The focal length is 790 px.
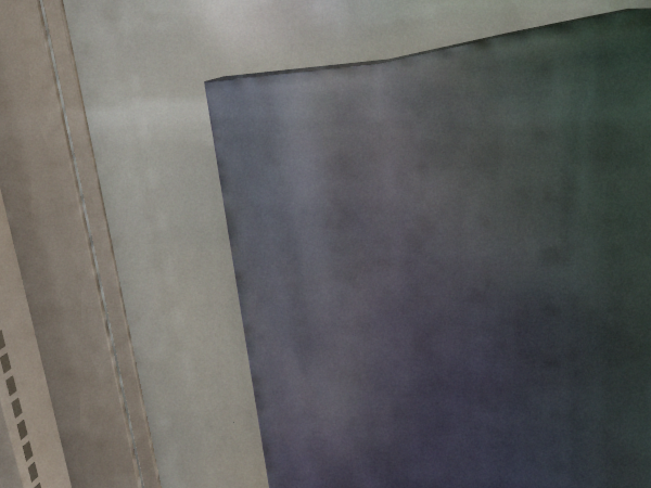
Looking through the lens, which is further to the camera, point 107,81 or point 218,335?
point 218,335

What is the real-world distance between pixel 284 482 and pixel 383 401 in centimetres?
11.1

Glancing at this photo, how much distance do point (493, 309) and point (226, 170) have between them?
8.03 inches

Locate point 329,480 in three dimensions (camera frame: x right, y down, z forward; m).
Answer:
(0.003, 0.180, 0.601)

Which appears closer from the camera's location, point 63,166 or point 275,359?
point 275,359

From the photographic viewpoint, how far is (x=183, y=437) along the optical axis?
84.2cm

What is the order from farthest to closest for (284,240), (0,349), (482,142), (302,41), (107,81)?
1. (0,349)
2. (107,81)
3. (302,41)
4. (284,240)
5. (482,142)

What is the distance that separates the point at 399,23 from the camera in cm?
65.7

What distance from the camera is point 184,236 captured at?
77.0cm

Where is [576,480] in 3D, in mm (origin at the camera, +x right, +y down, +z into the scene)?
(174, 164, 547)

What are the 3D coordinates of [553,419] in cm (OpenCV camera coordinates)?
(15.5, 11.9, 53.8)

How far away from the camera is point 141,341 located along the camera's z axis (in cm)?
81.9

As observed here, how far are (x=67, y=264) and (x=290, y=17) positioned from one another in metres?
0.34

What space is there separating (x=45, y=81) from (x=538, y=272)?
1.640 ft

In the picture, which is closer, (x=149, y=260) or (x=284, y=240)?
(x=284, y=240)

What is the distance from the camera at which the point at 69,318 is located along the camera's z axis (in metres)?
0.83

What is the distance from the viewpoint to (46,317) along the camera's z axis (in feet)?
2.74

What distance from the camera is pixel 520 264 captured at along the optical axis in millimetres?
513

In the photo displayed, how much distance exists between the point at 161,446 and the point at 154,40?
1.392 feet

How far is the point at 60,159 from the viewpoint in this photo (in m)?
0.77

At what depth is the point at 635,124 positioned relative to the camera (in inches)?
18.48

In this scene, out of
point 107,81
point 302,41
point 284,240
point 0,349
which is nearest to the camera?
point 284,240

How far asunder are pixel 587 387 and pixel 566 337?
3.8 centimetres
